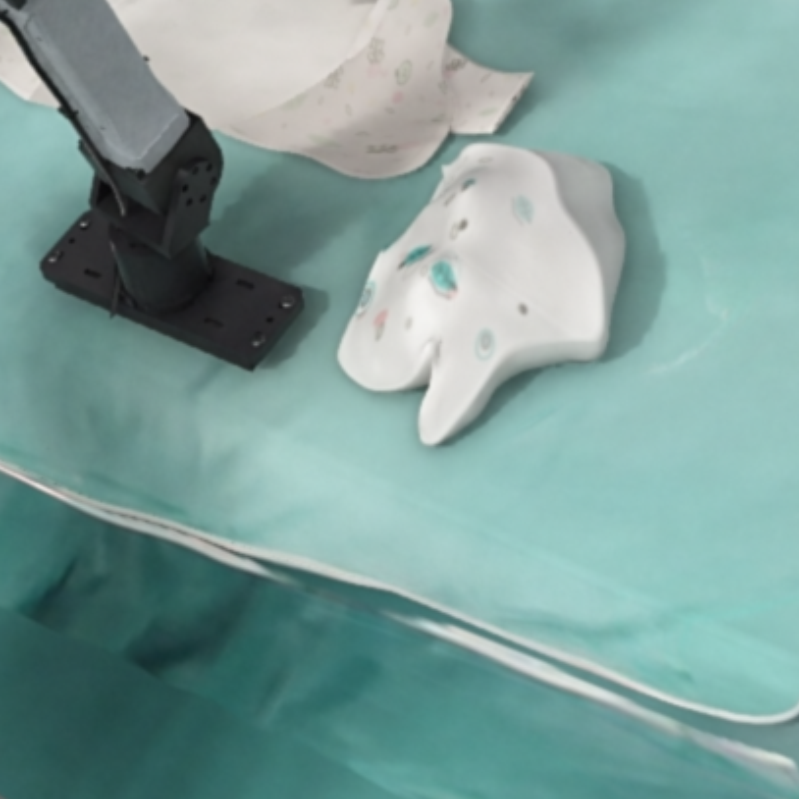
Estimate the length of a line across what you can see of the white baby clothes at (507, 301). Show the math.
Real size ≈ 15.6 cm
Endpoints: (407, 229), (591, 361)
Size in the image = √((591 − 407)² + (361 − 229)²) = 226 px
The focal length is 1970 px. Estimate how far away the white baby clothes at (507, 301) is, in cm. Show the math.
Distance from the camera = focal length × real size / size in the image = 1970 × 15.6 / 226 = 136.0 cm
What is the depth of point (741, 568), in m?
1.209
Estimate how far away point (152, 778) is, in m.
1.343
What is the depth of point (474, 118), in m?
1.486
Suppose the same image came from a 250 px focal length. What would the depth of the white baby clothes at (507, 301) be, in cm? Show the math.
Distance from the camera = focal length × real size / size in the image = 250 × 15.6 / 226 = 17.3 cm
